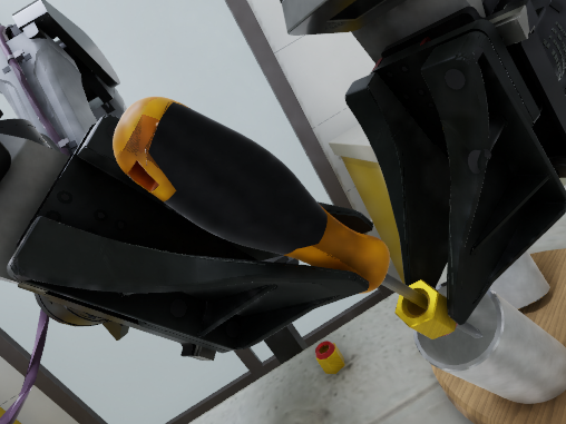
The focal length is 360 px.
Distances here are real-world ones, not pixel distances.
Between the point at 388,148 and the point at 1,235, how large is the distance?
0.171 m

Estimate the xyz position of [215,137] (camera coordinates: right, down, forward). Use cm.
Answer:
(-1.8, -2.0, 11.0)

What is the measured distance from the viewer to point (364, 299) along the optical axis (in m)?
1.662

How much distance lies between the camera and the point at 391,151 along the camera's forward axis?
18.5 centimetres

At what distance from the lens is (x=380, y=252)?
144mm

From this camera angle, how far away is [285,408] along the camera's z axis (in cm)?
33.2

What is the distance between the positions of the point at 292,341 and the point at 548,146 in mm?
578

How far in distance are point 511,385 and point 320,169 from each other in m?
1.340

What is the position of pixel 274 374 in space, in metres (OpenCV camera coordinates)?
(-0.005, 0.188, 0.387)

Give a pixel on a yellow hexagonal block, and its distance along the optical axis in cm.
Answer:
(436, 326), 16.4 cm

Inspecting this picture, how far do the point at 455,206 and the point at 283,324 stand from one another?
93 millimetres

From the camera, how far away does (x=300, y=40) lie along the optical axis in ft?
4.649

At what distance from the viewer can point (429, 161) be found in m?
0.193

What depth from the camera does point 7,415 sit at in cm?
19.6

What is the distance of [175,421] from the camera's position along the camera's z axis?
1.609 m
